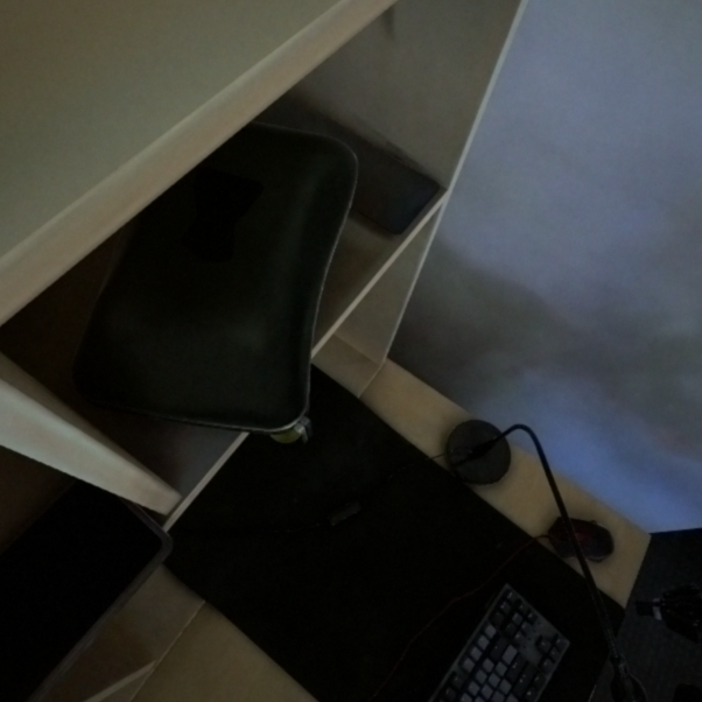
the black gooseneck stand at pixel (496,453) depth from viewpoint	88 centimeters
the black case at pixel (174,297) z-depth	28 centimeters
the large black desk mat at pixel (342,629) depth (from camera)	76 centimeters
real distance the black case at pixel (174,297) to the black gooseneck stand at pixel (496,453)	73 centimeters
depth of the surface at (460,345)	140 centimeters
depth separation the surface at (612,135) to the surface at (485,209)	25 centimeters
